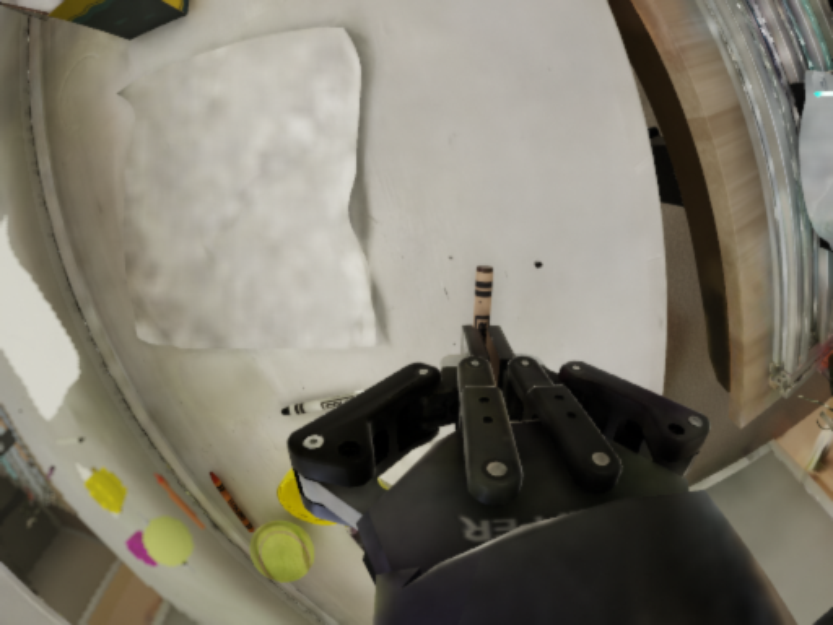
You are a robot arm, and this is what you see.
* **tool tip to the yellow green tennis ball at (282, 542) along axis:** 1.6cm.
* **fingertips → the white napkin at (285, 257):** 12.5cm.
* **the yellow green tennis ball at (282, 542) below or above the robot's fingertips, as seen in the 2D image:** Below.
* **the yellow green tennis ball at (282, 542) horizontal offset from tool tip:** 14.9cm left.
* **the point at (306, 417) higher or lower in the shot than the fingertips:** Lower.
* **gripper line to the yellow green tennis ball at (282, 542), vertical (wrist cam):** 20.6cm down.
